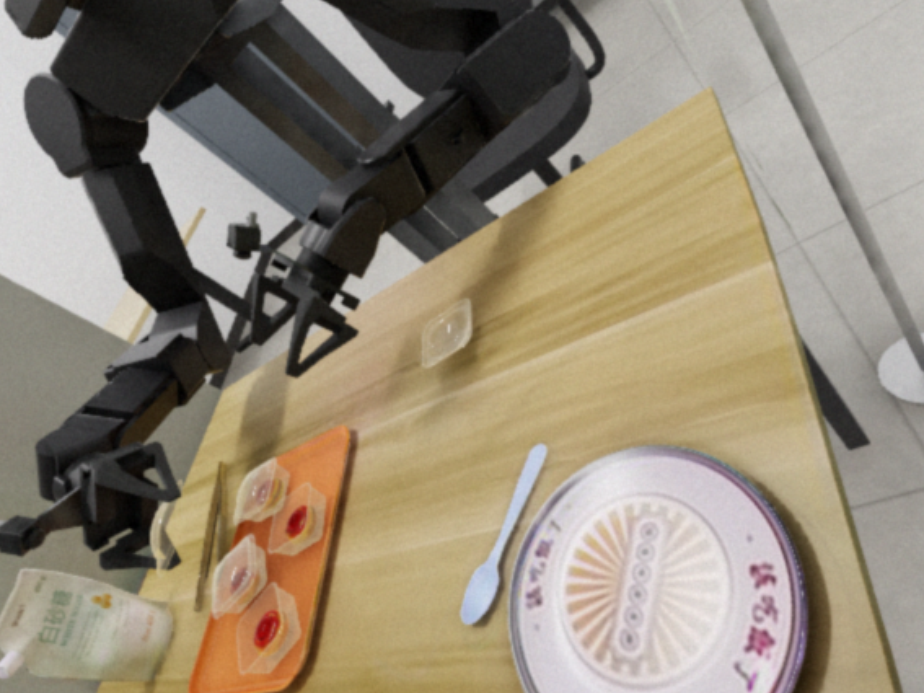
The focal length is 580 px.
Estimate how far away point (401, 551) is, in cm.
55.4
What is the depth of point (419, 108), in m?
0.665
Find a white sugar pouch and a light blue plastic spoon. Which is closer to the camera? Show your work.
White sugar pouch: pixel (139, 633), depth ~ 74.6 cm
Light blue plastic spoon: pixel (478, 582), depth ~ 46.6 cm
Comparison: 46.6 < 74.6
Closer: light blue plastic spoon
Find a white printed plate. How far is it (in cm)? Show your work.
Location: (636, 648)
Edges: (507, 616), (807, 616)
Apparent size = 807 - 507 = 300 px
Physical size ~ 19.3 cm
Distance = focal length * physical size / apparent size = 580 * 19.3 / 300 = 37.3 cm
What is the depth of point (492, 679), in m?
0.417
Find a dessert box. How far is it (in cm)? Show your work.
Location: (279, 537)
Edges: (292, 555), (304, 482)
Apparent size = sqrt((304 - 292)**2 + (555 - 482)**2) = 74 px
Physical size ~ 8.1 cm
Distance = focal length * physical size / apparent size = 580 * 8.1 / 74 = 63.5 cm
